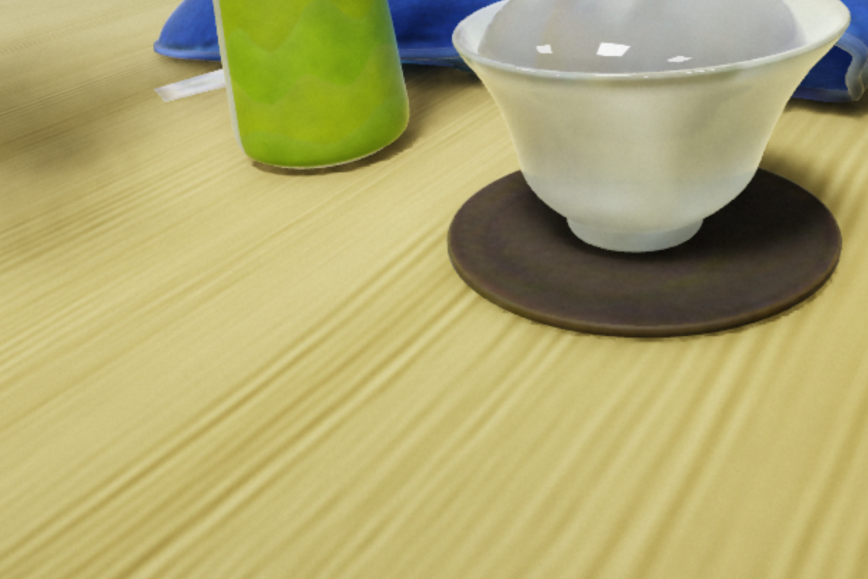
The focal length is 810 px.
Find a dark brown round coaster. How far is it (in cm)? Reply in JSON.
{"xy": [774, 239], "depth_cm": 20.1}
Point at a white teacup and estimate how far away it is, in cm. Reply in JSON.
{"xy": [610, 153], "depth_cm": 17.3}
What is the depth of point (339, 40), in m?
0.256
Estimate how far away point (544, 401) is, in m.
0.164
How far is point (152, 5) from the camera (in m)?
0.577
